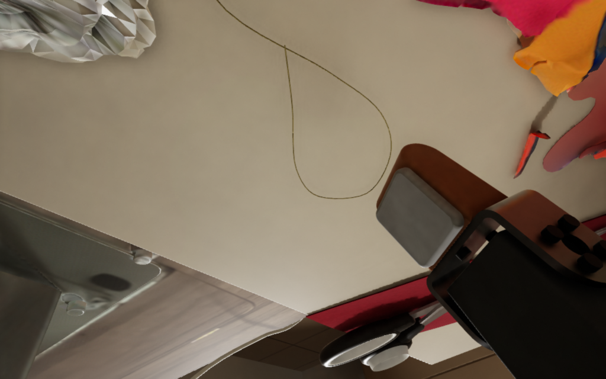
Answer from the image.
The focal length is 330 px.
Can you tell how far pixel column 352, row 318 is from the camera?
10.9 inches
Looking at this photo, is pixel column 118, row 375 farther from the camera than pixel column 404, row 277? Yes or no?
yes
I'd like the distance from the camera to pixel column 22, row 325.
9.1 inches
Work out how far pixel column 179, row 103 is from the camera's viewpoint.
4.6 inches
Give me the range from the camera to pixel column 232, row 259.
7.5 inches
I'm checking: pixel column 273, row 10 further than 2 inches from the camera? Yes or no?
yes
